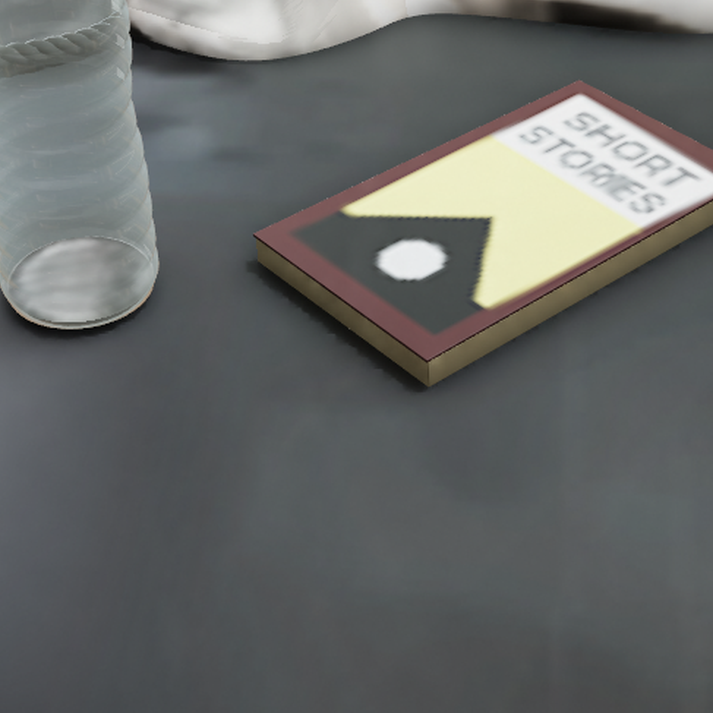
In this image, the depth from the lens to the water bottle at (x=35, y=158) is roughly 90.1 cm.
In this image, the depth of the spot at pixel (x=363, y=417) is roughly 90.2 cm.
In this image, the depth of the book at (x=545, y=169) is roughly 100.1 cm.
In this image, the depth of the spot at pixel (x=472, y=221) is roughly 97.4 cm.
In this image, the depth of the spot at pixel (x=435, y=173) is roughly 100.2 cm.
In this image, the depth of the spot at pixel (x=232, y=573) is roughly 83.9 cm.
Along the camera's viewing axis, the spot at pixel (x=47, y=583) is 83.9 cm out.
